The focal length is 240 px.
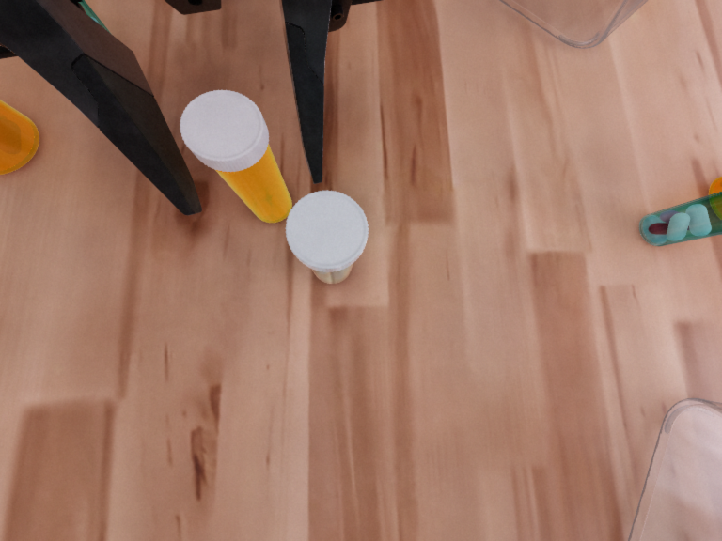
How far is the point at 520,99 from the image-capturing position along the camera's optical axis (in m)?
0.169

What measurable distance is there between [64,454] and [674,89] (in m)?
0.440

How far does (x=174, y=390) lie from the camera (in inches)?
4.78

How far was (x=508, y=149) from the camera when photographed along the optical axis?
0.162 m

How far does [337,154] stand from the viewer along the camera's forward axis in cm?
15.0

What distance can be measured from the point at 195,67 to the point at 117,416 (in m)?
0.199

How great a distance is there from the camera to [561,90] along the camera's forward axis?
174 mm

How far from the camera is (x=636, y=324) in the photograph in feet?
0.492

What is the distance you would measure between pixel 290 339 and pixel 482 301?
0.112m

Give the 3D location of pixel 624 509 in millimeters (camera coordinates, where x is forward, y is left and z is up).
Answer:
(132, -142, -129)

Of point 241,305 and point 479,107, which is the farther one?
point 479,107

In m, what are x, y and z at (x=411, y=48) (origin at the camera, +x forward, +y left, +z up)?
(0.168, -0.035, 0.153)

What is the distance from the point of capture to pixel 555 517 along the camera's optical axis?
0.128 m

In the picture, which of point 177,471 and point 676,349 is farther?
point 676,349

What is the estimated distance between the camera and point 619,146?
0.170m

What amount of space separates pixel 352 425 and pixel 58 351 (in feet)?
0.490
